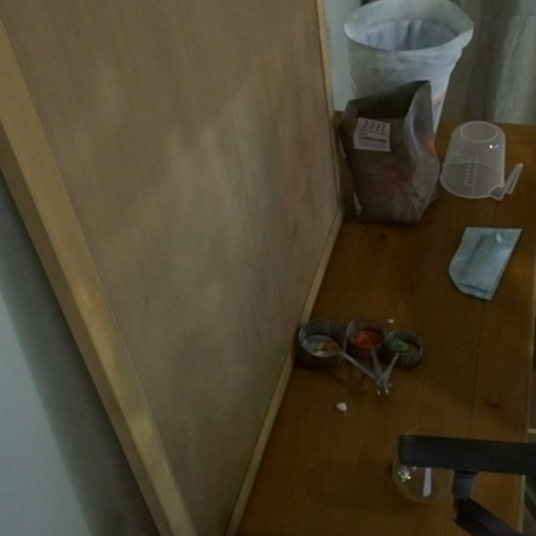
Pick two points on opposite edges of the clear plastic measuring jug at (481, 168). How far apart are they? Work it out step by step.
Physical span ≈ 15.6 cm
Edge pixels: (473, 197), (494, 124)
Span in pixels = √((494 - 473)² + (197 - 124)²) = 76 px
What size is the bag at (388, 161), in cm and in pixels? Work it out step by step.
Physical span ≈ 26.6 cm
Edge pixels: (381, 91), (395, 221)
Span in pixels = √((395 - 381)² + (221 - 91)²) = 131 px
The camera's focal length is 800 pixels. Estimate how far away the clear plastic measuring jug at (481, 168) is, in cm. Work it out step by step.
Distance = focal length × physical span / span in pixels = 800 × 15.6 / 76 = 164.2 cm
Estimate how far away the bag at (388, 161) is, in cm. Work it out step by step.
Distance = focal length × physical span / span in pixels = 800 × 26.6 / 131 = 162.4 cm
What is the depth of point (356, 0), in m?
2.195
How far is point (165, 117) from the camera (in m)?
0.856
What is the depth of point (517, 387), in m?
1.318
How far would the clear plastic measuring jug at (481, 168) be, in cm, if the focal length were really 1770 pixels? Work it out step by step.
Distance = focal length × physical span / span in pixels = 1770 × 15.6 / 76 = 363.3 cm
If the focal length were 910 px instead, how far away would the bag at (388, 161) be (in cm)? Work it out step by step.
Distance = focal length × physical span / span in pixels = 910 × 26.6 / 131 = 184.8 cm
